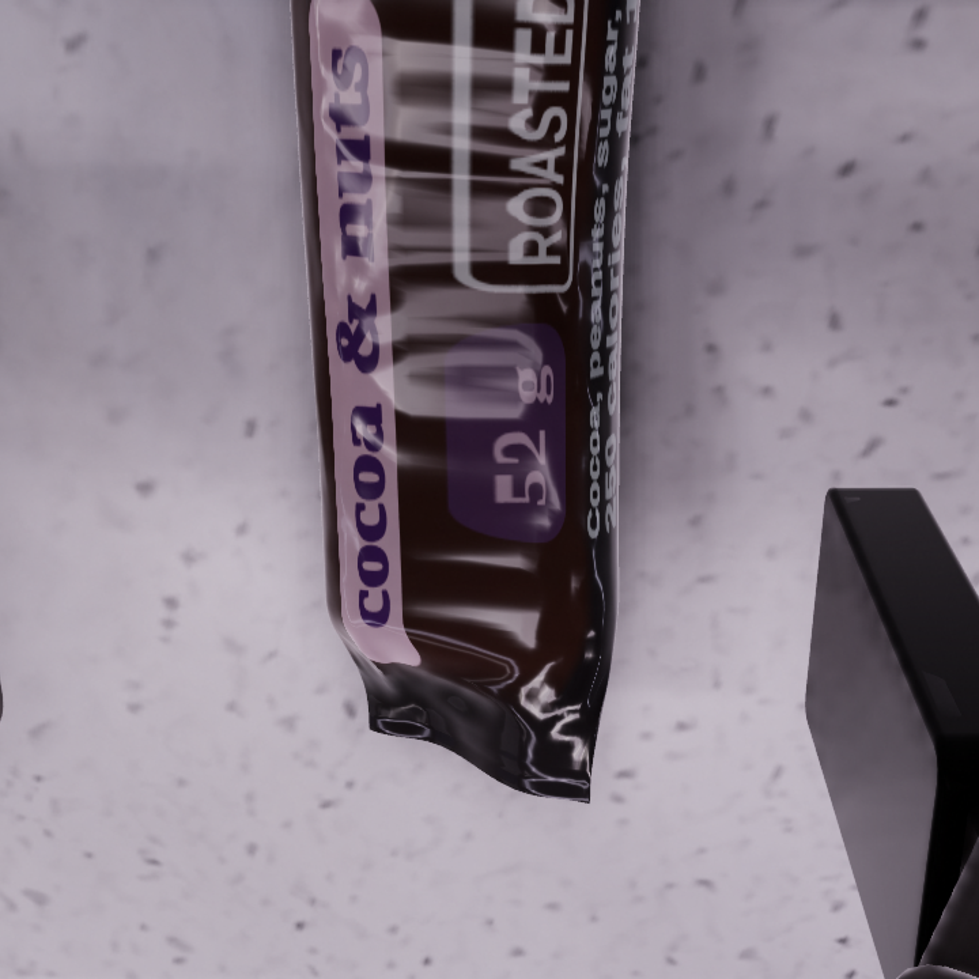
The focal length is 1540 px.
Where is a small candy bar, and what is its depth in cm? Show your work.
Pixel: (449, 575)
Edge pixels: (315, 401), (619, 401)
Apparent span = 619 - 315 = 304 px
True span: about 3.5 cm
Distance from the camera = focal length * true span / apparent span = 1540 * 3.5 / 304 = 17.7 cm
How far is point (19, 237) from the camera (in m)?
0.189
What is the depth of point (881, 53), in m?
0.179
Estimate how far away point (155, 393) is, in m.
0.198
